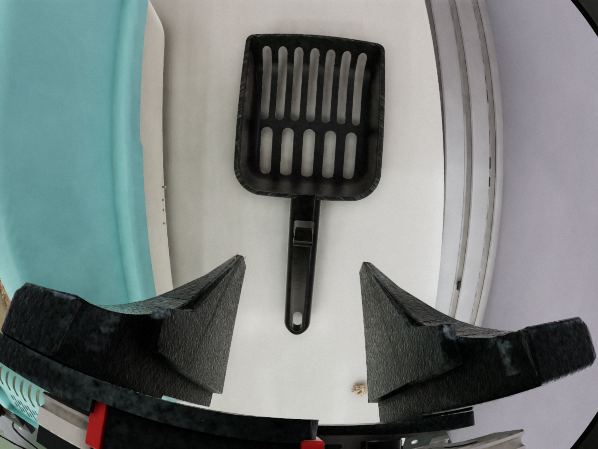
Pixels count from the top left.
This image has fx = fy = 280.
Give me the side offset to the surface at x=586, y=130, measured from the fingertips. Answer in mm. Laterally, the surface at x=586, y=130 lies away from the gripper tips by 210 millimeters to the right.
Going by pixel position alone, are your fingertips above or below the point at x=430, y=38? The fingertips appear below the point at x=430, y=38 in the photo.
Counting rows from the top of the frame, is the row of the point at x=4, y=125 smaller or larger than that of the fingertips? The row number is smaller for the point at x=4, y=125.
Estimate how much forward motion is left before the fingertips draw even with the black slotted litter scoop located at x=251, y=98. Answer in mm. Only counting the approach direction, the black slotted litter scoop located at x=251, y=98 is forward of the fingertip plane by 111 millimeters.
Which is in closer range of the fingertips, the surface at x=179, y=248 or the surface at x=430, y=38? The hand is nearer to either the surface at x=179, y=248 or the surface at x=430, y=38, and that one is the surface at x=179, y=248.
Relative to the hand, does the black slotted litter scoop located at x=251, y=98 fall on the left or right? Aligning the TCP with the black slotted litter scoop located at x=251, y=98 requires a shift to the left.
